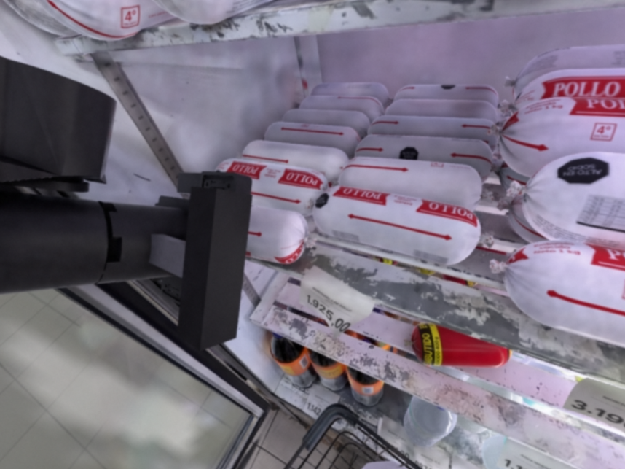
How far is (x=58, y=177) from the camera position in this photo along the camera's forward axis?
0.490 feet

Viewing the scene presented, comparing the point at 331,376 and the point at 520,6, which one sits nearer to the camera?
the point at 520,6

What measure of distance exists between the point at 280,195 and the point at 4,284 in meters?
0.255

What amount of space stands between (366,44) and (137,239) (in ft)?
1.929

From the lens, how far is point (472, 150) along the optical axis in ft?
1.093

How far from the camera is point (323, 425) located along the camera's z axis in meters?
0.477

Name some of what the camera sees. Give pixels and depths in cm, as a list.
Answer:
- long white sausage (622, 206): 18.5 cm

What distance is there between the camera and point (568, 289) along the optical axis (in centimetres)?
19.4

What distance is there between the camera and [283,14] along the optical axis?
0.130m

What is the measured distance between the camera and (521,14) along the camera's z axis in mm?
96

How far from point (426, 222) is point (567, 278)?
0.358 ft

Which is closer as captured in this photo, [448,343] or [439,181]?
[439,181]

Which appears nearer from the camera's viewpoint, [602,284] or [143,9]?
[143,9]

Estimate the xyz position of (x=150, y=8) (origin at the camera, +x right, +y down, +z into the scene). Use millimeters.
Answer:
(-99, -138, 165)

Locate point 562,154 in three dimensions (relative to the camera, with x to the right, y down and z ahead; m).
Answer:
(0.220, -0.071, 0.239)

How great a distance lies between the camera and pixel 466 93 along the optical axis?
44.8cm

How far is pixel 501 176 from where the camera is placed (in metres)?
0.338

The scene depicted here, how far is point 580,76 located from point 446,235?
0.695ft
